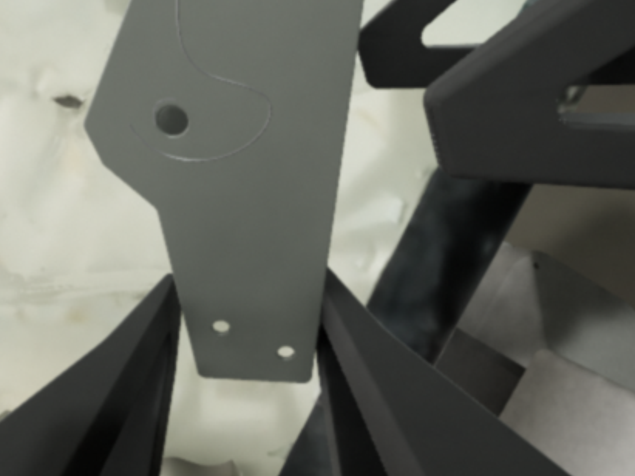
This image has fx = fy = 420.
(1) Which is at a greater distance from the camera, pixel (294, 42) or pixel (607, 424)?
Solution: pixel (607, 424)
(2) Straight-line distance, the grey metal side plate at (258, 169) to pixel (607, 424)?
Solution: 31.7 centimeters
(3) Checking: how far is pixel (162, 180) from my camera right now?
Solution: 7.7 centimeters
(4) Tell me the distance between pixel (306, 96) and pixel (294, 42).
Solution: 1.0 centimeters
